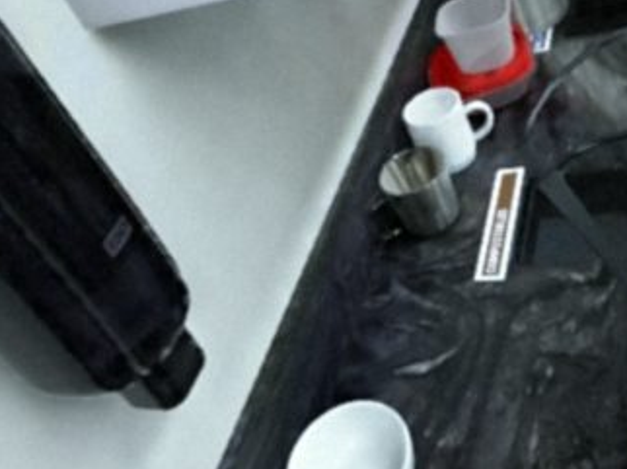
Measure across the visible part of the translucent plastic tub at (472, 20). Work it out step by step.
True size ≈ 8.9 cm
Opposite edges: (446, 40), (510, 24)
Apparent size = √((510 − 446)² + (40 − 24)²) = 66 px
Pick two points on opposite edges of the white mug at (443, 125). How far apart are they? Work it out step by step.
True size ≈ 10.2 cm
Opposite edges: (407, 105), (474, 143)
Apparent size = √((474 − 407)² + (143 − 105)²) = 77 px
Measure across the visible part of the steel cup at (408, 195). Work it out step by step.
True size ≈ 10.2 cm
Opposite edges: (397, 155), (419, 235)
Apparent size = √((419 − 397)² + (235 − 155)²) = 83 px
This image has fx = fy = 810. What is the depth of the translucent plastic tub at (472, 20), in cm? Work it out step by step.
Distance = focal length × true size ÷ apparent size = 810 × 8.9 ÷ 66 = 109.2 cm
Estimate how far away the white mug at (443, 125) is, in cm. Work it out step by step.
Distance = focal length × true size ÷ apparent size = 810 × 10.2 ÷ 77 = 107.3 cm
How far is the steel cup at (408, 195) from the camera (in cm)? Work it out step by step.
Distance = focal length × true size ÷ apparent size = 810 × 10.2 ÷ 83 = 99.5 cm
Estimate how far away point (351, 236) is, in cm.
93.4
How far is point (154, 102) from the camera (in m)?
0.687
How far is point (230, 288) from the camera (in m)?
0.749
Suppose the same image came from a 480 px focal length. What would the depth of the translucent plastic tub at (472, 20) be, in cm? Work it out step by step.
Distance = focal length × true size ÷ apparent size = 480 × 8.9 ÷ 66 = 64.7 cm
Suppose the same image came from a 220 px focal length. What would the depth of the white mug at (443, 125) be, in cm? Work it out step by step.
Distance = focal length × true size ÷ apparent size = 220 × 10.2 ÷ 77 = 29.1 cm
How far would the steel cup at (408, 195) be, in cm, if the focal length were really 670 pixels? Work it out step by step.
Distance = focal length × true size ÷ apparent size = 670 × 10.2 ÷ 83 = 82.3 cm
